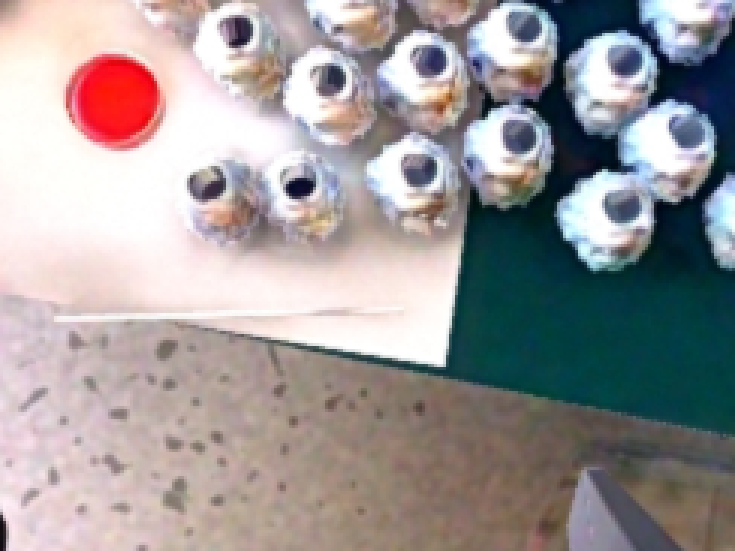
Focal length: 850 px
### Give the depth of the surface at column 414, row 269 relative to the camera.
approx. 39 cm

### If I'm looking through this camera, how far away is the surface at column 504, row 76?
approx. 39 cm

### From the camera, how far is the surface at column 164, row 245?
approx. 40 cm

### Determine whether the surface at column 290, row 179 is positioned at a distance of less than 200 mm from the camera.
no

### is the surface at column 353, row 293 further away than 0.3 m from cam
yes

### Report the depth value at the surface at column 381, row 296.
approx. 39 cm

